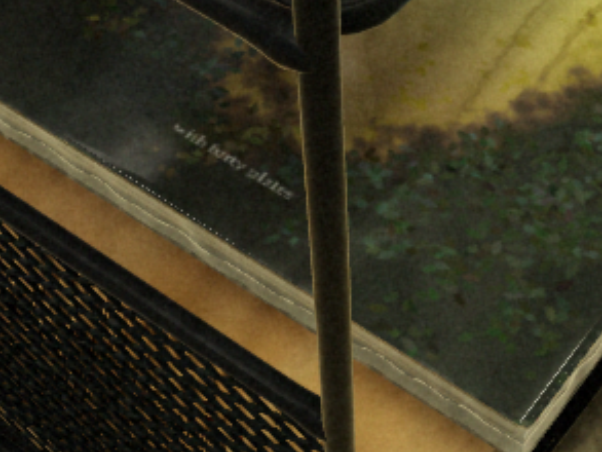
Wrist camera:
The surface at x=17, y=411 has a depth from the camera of 26.2 cm.
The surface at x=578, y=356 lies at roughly 25.5 cm from the camera.
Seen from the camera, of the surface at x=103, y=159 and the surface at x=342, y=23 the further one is the surface at x=103, y=159.
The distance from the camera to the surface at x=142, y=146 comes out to 28.3 cm.
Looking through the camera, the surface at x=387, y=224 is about 27.1 cm away.
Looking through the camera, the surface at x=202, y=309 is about 27.9 cm away.
